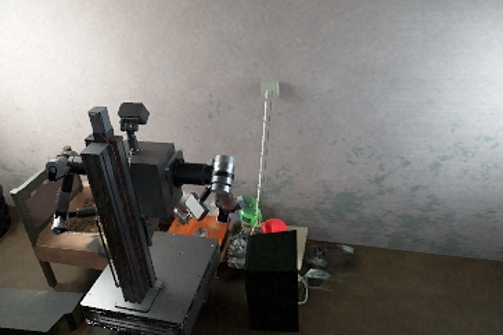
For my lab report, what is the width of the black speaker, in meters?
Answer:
0.24 metres.
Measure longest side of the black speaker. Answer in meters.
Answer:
0.49 metres.
